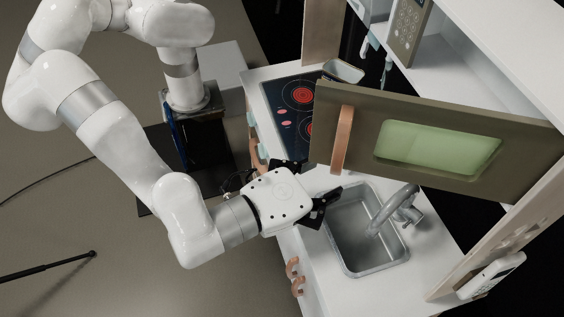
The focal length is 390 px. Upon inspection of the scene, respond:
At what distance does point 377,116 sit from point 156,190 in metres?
0.35

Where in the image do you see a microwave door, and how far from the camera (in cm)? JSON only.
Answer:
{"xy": [478, 170], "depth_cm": 41.5}

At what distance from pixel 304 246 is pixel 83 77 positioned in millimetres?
479

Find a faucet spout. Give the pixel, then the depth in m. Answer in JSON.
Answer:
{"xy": [398, 200], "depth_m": 0.648}

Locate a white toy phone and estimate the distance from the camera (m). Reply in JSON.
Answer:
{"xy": [502, 270], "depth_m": 0.536}

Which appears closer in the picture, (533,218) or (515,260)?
(533,218)

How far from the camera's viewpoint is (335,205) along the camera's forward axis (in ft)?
2.81

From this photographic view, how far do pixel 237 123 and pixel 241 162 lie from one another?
0.20m

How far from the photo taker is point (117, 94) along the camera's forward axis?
5.497 feet

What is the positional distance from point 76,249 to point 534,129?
131.5 centimetres

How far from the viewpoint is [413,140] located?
40.7 cm

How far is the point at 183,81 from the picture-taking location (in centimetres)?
101.7

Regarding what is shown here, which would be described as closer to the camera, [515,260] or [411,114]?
[411,114]

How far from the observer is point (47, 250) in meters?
1.26

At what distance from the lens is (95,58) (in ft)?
5.95

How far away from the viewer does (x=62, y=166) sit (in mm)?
1451

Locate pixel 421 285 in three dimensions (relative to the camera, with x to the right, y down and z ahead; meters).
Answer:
(0.254, 0.232, 0.708)

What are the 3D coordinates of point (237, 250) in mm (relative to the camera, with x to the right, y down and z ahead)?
(-146, 298, 1263)

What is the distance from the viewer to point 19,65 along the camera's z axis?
64.6 centimetres

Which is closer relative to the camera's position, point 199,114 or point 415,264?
point 415,264
